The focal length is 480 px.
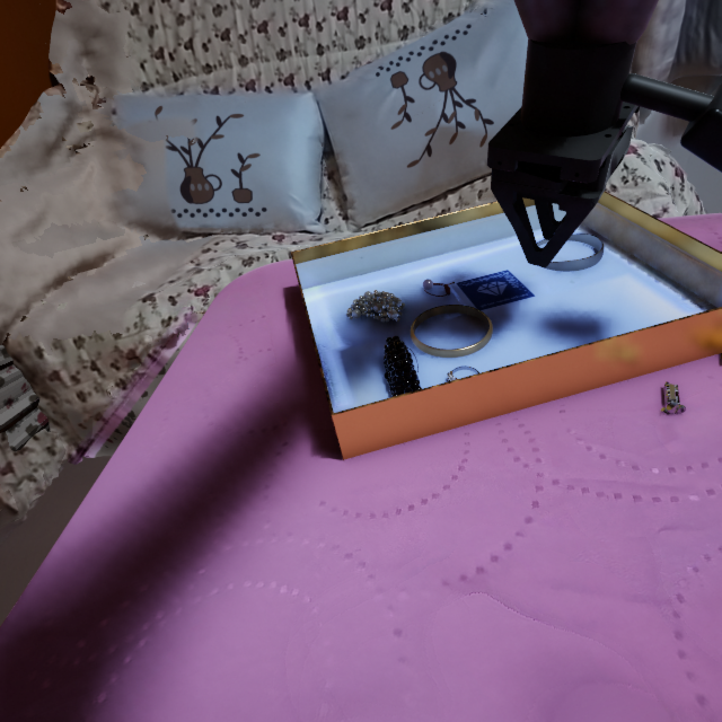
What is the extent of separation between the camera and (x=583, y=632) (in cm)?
21.5

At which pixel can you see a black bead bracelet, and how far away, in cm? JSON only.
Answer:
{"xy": [402, 377], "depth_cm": 34.0}

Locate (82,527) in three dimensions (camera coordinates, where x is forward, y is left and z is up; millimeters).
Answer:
(303, 174, -104)

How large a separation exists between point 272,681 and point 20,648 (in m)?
0.14

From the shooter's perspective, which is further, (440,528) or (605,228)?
(605,228)

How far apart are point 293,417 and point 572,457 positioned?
0.610 ft

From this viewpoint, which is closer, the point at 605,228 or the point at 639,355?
the point at 639,355

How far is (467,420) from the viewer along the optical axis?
0.32 metres

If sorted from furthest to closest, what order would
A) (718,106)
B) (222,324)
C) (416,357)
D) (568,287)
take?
(222,324)
(568,287)
(416,357)
(718,106)

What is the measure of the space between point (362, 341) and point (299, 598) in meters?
0.21

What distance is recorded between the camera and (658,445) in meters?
0.29

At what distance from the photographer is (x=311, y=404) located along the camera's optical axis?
0.36 meters

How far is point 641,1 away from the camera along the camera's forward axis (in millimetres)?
227

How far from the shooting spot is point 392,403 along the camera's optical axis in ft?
0.96

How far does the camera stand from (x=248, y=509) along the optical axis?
294mm

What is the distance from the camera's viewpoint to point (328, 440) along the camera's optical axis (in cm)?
32.8

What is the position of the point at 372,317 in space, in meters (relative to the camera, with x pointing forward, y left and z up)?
(0.433, -0.011, 0.039)

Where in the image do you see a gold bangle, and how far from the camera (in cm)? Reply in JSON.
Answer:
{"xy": [440, 352], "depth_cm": 37.1}

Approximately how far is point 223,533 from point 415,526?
11.2 cm

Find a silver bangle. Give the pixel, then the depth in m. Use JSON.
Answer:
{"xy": [569, 265], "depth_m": 0.438}
